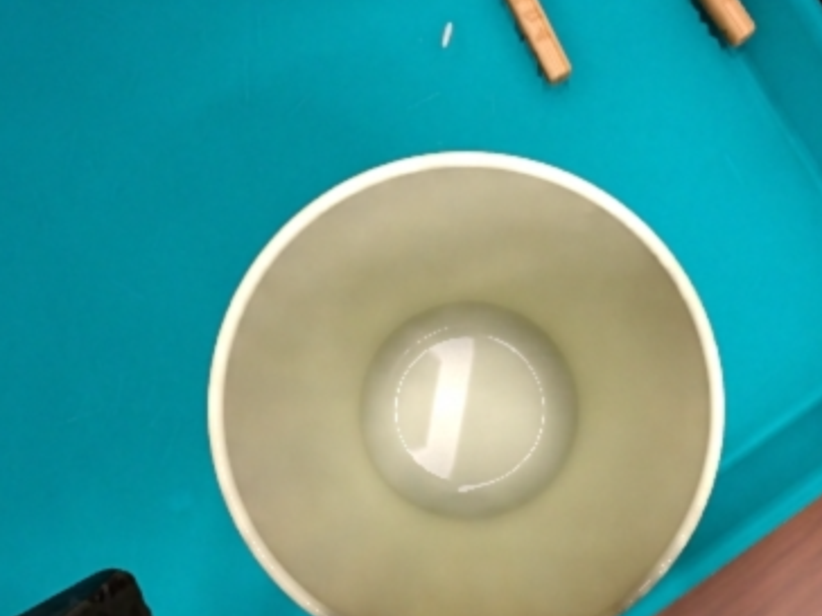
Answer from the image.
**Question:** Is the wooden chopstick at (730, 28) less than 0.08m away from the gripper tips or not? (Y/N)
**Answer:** N

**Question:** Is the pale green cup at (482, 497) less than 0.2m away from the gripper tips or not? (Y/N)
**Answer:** Y

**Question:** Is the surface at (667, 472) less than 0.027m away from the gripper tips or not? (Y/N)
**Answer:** N

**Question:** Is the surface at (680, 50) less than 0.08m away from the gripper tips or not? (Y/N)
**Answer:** N

